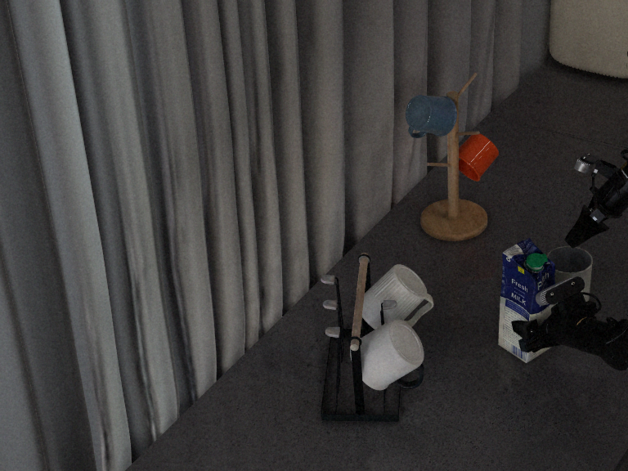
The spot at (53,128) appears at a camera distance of 1.95 m.
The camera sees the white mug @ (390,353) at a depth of 2.31 m.
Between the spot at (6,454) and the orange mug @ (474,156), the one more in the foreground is the spot at (6,454).
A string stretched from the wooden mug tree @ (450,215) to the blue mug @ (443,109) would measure 0.27 m.
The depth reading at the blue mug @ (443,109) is 2.64 m.
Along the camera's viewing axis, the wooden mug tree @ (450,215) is 2.83 m out.
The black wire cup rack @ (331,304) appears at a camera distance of 2.40 m.
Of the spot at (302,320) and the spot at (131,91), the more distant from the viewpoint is the spot at (302,320).
